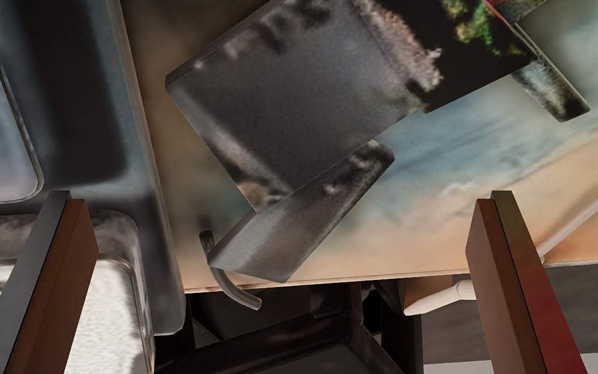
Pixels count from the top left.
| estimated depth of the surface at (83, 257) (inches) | 5.2 |
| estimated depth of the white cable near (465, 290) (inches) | 11.0 |
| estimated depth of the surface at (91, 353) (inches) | 7.7 |
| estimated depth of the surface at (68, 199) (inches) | 5.2 |
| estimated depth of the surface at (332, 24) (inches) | 6.2 |
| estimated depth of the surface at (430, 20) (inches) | 6.3 |
